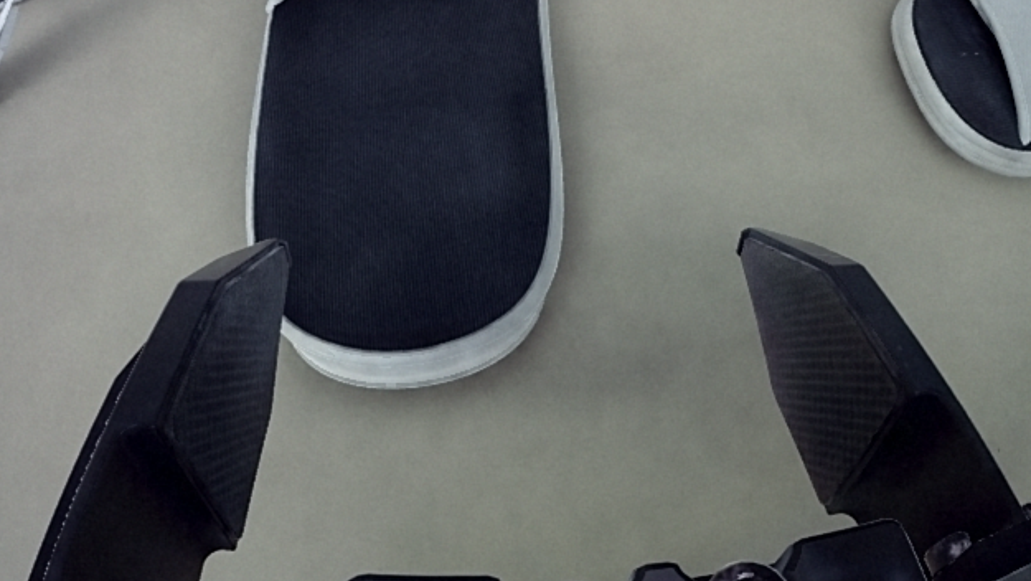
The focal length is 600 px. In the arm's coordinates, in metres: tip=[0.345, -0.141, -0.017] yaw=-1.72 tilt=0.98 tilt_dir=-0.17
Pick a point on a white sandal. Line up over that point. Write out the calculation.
White sandal: pixel (423, 83)
Going straight down, the gripper lands at: (516, 288)
Gap right in the picture ≈ -0.022 m
Gap up in the picture ≈ 0.058 m
Picture right, in the arm's axes = (cos(yaw), sin(yaw)) = (cos(-1.72), sin(-1.72)) = (-0.149, -0.989)
Picture up, in the arm's axes = (-sin(yaw), cos(yaw)) = (0.989, -0.149)
Move = gap right × picture right + gap up × picture up = -0.022 × (-0.149, -0.989) + 0.058 × (0.989, -0.149) = (0.061, 0.013) m
New position = tip + move = (0.345, -0.141) + (0.061, 0.013) = (0.406, -0.128) m
Distance to move = √(0.061² + 0.013²) = 0.062 m
Lined up to begin with (within 0.02 m)? 0.062 ≥ 0.02, so no
